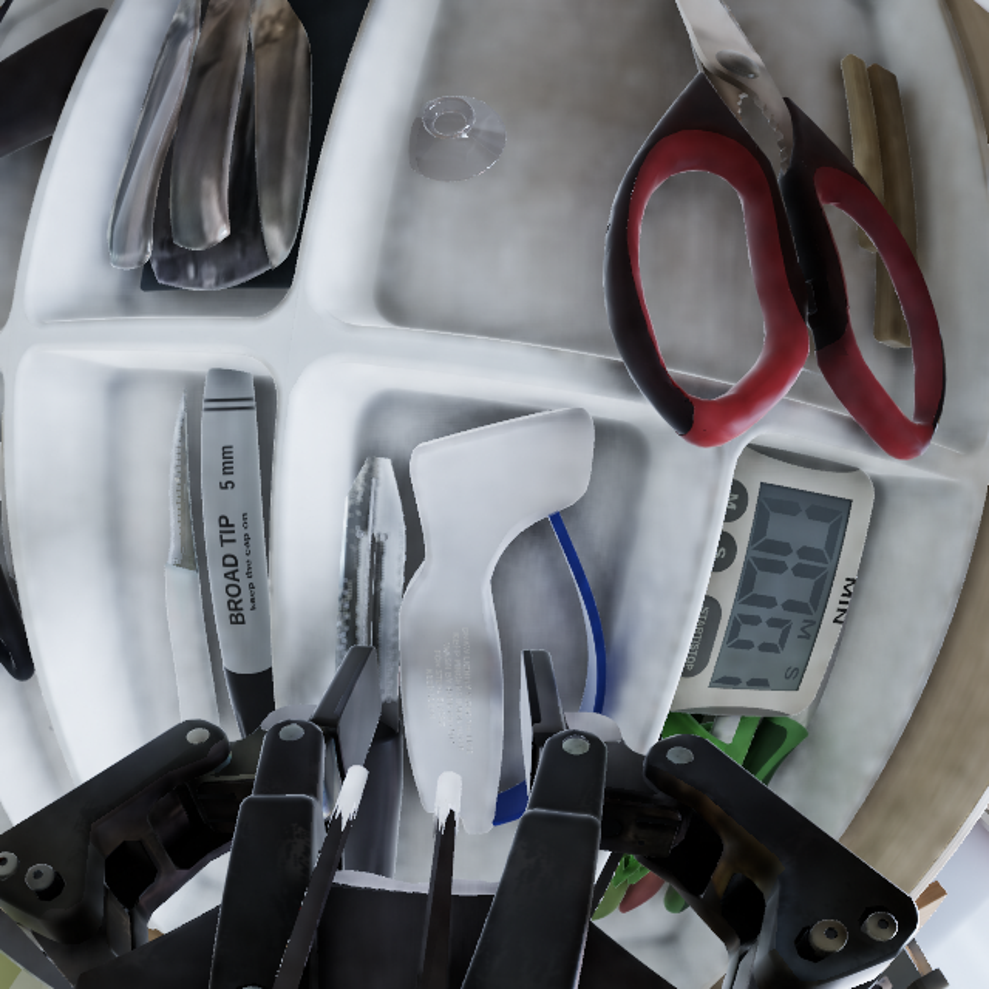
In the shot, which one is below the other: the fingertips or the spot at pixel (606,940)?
the spot at pixel (606,940)
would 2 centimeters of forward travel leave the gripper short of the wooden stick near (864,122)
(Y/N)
N
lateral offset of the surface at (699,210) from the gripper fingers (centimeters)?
7.2 centimeters to the right
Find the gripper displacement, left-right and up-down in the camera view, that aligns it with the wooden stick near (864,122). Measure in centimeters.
14.2 centimeters to the right / 18.2 centimeters up
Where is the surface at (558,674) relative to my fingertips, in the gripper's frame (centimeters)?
3.2 centimeters to the right / 1.1 centimeters down / 1.9 centimeters forward
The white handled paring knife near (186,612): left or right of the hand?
left
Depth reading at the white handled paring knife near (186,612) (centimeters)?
about 14.1 centimeters
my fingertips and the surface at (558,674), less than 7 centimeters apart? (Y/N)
Y
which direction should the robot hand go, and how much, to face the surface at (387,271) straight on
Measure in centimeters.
1.8 centimeters to the left / 11.0 centimeters up
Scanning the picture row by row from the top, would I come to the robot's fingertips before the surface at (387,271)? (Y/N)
N
